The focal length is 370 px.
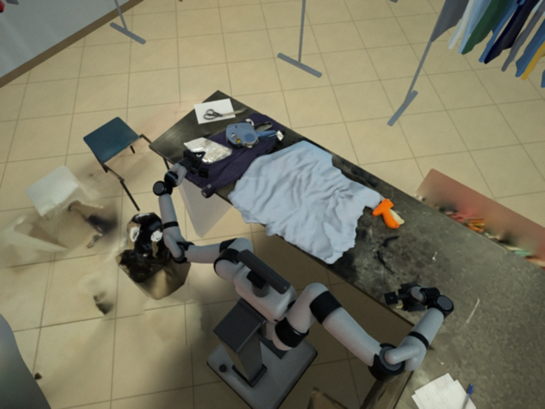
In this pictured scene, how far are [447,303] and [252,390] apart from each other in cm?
132.4

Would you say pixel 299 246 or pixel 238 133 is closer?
pixel 299 246

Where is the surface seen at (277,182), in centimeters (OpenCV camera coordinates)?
(2.1, -10.0, 172.8)

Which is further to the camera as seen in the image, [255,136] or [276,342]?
[255,136]

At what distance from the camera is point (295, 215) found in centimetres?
164.1

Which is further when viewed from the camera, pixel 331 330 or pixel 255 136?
pixel 255 136

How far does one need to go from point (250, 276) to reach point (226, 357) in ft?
4.196

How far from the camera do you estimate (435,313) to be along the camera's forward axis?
1.133 m

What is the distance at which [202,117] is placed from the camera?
195.9 cm

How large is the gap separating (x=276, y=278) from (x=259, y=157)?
2.788 feet

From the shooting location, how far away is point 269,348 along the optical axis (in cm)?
216.0

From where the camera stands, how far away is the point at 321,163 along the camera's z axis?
1.750m

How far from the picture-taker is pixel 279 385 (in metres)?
2.066

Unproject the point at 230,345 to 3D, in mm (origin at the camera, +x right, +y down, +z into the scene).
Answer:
(-136, 454, 1197)

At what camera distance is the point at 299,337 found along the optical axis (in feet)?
3.736

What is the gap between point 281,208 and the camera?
166.1 cm

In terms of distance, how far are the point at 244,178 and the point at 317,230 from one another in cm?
42.7
